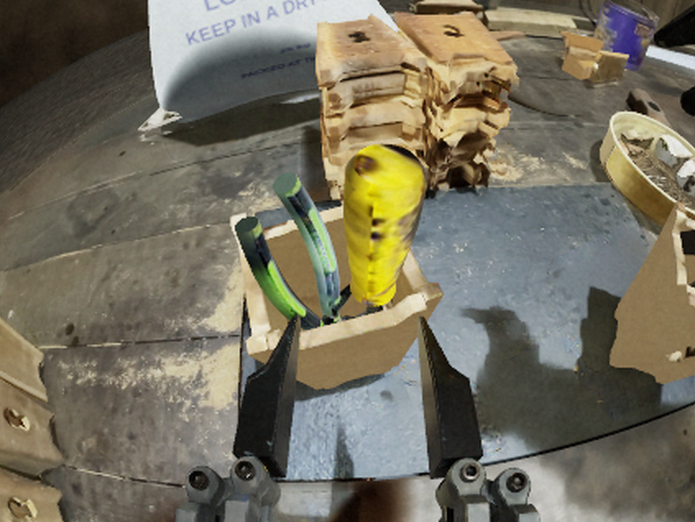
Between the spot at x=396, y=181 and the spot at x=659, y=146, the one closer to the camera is the spot at x=396, y=181.
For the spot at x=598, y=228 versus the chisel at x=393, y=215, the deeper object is the spot at x=598, y=228.
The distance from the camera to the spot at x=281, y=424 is 0.100 m.
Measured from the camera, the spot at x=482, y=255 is 0.408 m away.
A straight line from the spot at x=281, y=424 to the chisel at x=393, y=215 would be 0.093 m long.
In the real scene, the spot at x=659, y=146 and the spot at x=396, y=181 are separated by 0.659 m, point to point.
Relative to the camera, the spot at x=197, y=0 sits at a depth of 0.344 m.
